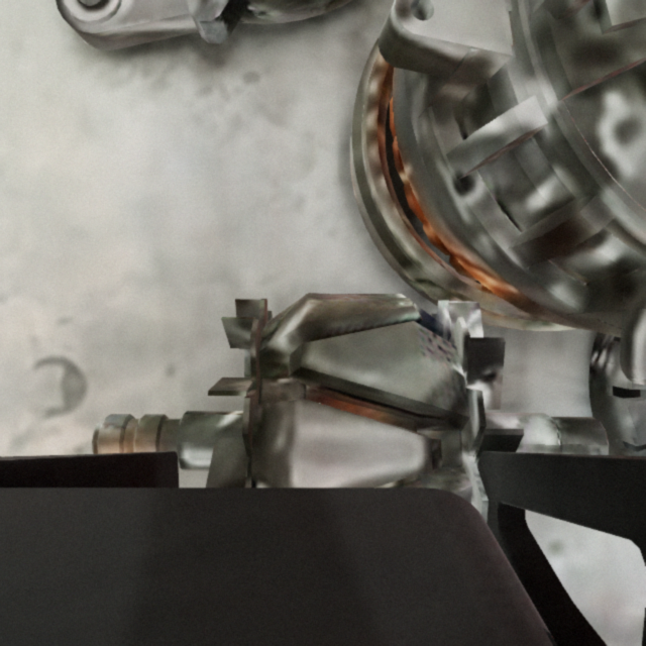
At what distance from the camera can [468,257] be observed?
13.8 centimetres

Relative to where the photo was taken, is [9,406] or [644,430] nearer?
[644,430]

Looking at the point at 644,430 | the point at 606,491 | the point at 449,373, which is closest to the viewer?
the point at 606,491

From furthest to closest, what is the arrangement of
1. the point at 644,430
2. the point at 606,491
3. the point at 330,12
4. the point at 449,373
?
the point at 330,12 → the point at 644,430 → the point at 449,373 → the point at 606,491

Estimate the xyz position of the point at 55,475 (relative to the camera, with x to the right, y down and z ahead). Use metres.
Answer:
(-0.036, 0.020, 0.071)

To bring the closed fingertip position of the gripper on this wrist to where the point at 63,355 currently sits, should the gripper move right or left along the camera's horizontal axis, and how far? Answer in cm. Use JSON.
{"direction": "left", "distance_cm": 9.8}

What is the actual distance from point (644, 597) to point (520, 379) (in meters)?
0.093

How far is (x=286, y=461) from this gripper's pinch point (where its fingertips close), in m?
0.015

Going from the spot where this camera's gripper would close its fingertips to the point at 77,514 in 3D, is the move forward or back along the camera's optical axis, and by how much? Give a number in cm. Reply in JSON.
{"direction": "back", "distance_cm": 8.1}

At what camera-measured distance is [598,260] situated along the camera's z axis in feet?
0.371

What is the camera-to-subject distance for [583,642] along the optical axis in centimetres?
8.9

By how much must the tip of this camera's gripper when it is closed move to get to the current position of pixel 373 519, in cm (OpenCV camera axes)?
(0.3, -2.1, -8.3)

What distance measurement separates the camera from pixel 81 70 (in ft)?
0.650

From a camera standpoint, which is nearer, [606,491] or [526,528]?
[606,491]

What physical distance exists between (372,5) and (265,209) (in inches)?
3.31

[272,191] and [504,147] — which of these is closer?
[504,147]

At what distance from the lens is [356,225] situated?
0.648 ft

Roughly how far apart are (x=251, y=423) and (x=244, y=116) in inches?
4.94

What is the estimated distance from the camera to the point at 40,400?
201 millimetres

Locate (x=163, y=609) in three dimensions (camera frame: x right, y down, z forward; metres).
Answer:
(-0.010, 0.018, 0.034)

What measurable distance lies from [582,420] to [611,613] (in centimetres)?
9.7

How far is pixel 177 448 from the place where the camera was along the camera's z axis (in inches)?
5.79

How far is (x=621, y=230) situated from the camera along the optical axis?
100 millimetres

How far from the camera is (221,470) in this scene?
0.120 metres

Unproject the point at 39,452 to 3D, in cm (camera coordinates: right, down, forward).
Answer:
(-10.6, 4.9, 20.1)

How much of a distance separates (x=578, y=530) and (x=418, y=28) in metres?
0.184

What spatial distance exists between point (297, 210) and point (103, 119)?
79 millimetres
